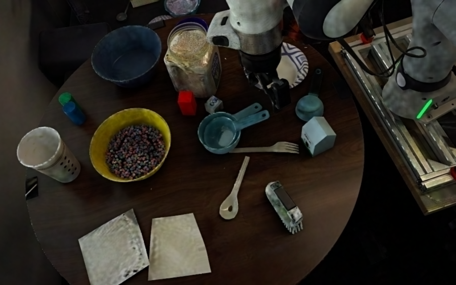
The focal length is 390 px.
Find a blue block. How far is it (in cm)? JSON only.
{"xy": [71, 107], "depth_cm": 88.7}
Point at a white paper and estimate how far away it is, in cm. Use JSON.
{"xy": [118, 251], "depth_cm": 77.8}
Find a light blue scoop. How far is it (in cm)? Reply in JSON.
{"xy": [247, 110], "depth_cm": 84.7}
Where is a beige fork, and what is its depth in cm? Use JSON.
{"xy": [280, 144], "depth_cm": 83.5}
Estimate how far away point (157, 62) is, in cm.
93.4
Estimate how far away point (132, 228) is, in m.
0.79
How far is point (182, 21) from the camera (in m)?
1.04
